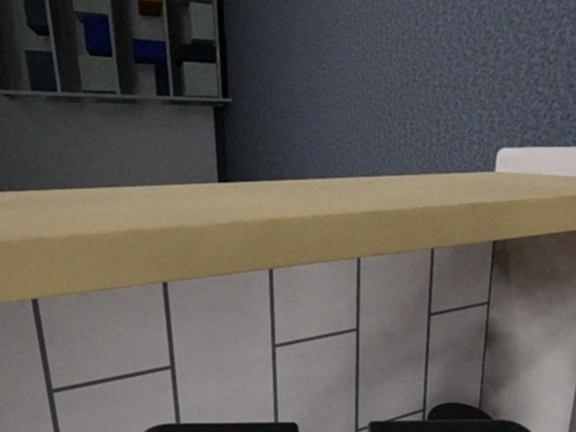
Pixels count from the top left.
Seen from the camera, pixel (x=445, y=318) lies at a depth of 18cm.
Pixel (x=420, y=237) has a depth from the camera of 8cm.
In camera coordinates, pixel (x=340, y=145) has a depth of 174cm.
